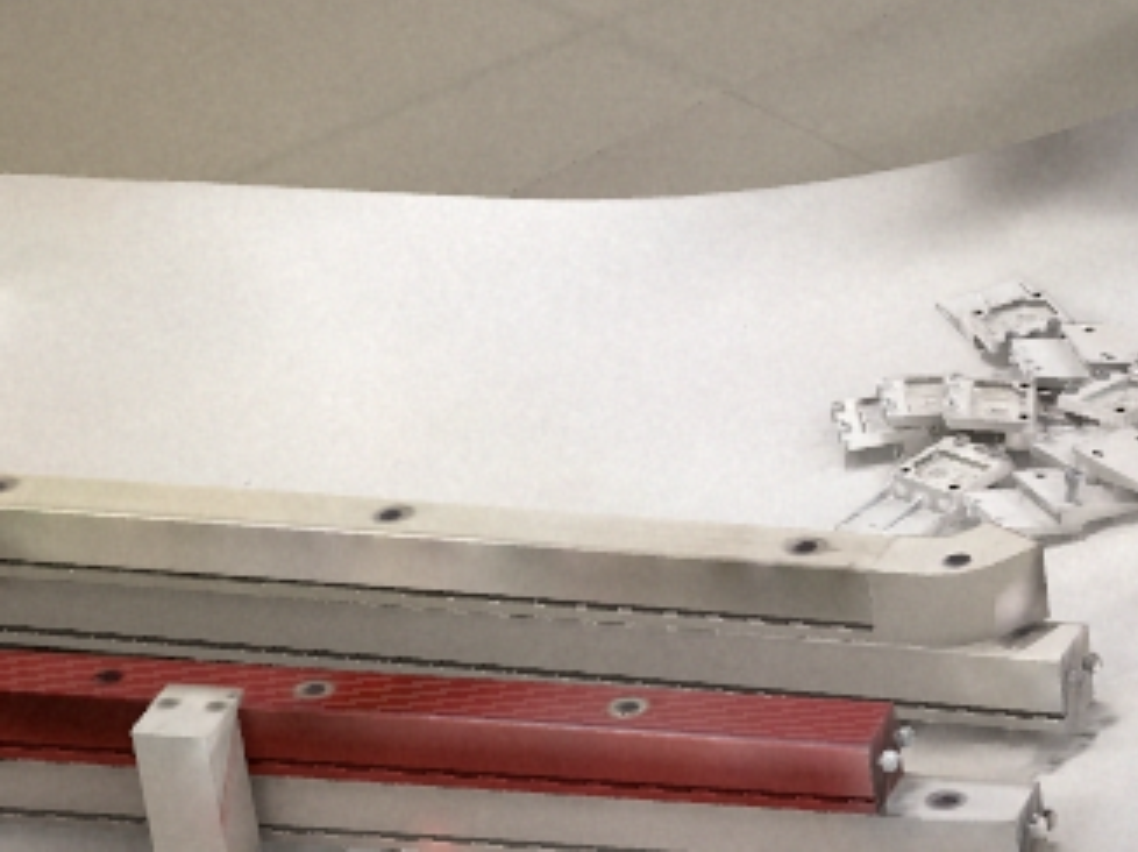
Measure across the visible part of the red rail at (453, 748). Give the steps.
Physical span ≈ 5.0 cm
Edges: (451, 788), (458, 677)
Span in the image = √((458 − 451)² + (788 − 677)²) = 111 px
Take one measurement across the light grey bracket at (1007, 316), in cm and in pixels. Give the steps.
Physical span ≈ 5.2 cm
Edges: (957, 331), (1057, 302)
Span in the image = √((1057 − 957)² + (331 − 302)²) = 104 px
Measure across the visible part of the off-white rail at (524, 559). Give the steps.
Physical span ≈ 4.9 cm
Edges: (521, 614), (527, 510)
Span in the image = √((527 − 521)² + (614 − 510)²) = 104 px
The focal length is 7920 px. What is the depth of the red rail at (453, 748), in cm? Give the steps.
Distance = focal length × physical span ÷ span in the image = 7920 × 5.0 ÷ 111 = 356.8 cm
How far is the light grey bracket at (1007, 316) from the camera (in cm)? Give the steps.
Distance = focal length × physical span ÷ span in the image = 7920 × 5.2 ÷ 104 = 396.0 cm
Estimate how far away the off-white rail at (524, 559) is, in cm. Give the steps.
Distance = focal length × physical span ÷ span in the image = 7920 × 4.9 ÷ 104 = 373.2 cm
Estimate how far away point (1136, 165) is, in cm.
414.5
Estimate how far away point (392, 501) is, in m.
3.727
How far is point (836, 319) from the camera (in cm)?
402.3
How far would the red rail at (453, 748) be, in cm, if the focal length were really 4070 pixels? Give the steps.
Distance = focal length × physical span ÷ span in the image = 4070 × 5.0 ÷ 111 = 183.3 cm
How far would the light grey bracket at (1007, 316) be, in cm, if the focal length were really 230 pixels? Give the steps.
Distance = focal length × physical span ÷ span in the image = 230 × 5.2 ÷ 104 = 11.5 cm
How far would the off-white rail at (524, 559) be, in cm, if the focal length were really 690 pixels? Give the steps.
Distance = focal length × physical span ÷ span in the image = 690 × 4.9 ÷ 104 = 32.5 cm
